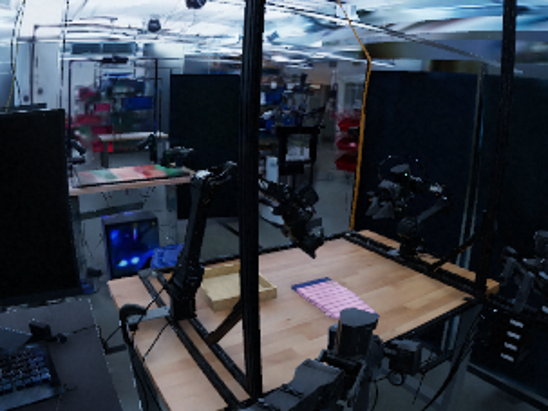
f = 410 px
- Give the depth of the trousers seen at column 326, row 290 relative to the camera. Answer in m.
= 1.3
- What distance separates the spot at pixel column 132, row 294 from the camera (m)?
= 1.3
- Tell me the distance from the camera to the spot at pixel column 275, row 212. Answer in m.
= 1.2
- How far away from the viewer does the spot at pixel column 411, row 76 sit (m)?
= 2.2
- Does the spot at pixel column 122, row 386 lie beyond 3 meters of the camera?
= no
- How far from the camera would you say the spot at pixel column 529, row 402 is (m)?
= 1.8
- please estimate depth for the spot at pixel column 46, row 149
Answer in m.
= 0.7
